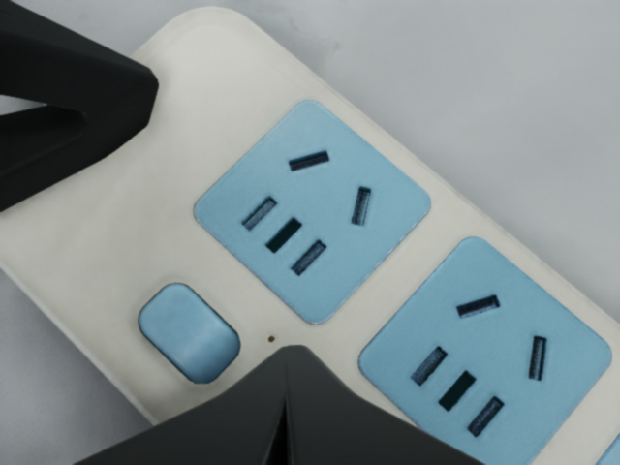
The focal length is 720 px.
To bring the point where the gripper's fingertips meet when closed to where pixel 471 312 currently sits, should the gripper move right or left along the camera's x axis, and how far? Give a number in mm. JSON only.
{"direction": "right", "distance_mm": 32}

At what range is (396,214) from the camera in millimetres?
136

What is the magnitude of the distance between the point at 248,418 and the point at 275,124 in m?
0.09

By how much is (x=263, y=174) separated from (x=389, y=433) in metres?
0.08

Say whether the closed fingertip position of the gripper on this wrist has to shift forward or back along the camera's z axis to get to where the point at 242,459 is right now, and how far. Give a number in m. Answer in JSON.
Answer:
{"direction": "back", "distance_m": 0.057}

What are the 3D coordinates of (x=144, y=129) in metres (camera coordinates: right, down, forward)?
(-0.032, -0.020, 0.142)

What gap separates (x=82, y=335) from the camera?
0.13 metres

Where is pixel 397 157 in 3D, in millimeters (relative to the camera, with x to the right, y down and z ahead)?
(17, -14, 140)

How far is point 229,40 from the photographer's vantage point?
147mm

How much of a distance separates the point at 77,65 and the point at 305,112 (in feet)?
0.14

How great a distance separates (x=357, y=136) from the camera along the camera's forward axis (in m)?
0.14

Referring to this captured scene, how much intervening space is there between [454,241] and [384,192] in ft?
0.05

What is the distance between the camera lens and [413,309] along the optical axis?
130mm

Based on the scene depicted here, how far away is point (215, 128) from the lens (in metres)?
0.14

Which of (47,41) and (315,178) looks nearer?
(47,41)

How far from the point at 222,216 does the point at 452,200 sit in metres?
0.04

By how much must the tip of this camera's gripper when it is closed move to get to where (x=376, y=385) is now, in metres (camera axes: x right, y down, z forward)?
(0.014, 0.003, 0.015)

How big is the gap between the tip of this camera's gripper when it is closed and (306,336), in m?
0.02

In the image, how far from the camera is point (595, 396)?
126mm

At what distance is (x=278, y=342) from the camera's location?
0.423 feet

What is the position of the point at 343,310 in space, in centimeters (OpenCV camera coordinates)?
(0.6, 1.4, 13.1)

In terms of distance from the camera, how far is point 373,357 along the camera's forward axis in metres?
0.13

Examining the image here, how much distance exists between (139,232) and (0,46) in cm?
4.2

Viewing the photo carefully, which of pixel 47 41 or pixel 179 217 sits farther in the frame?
pixel 179 217
